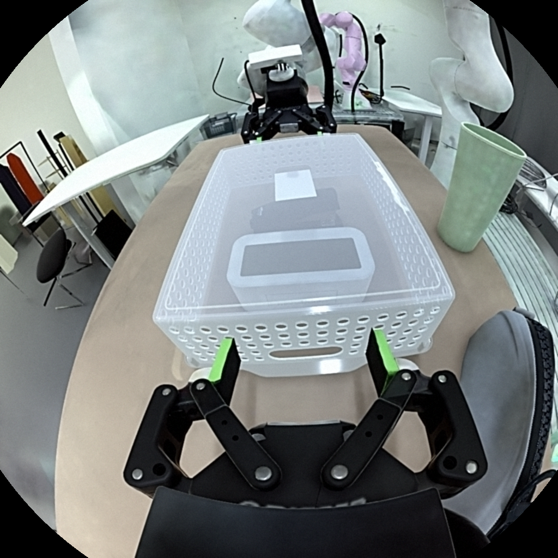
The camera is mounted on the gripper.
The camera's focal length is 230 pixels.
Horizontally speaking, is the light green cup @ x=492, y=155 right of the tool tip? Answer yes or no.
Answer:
Yes.
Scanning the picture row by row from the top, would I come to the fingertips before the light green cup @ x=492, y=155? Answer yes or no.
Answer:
No.
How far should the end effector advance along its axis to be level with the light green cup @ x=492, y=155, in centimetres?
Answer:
6.2 cm ahead.
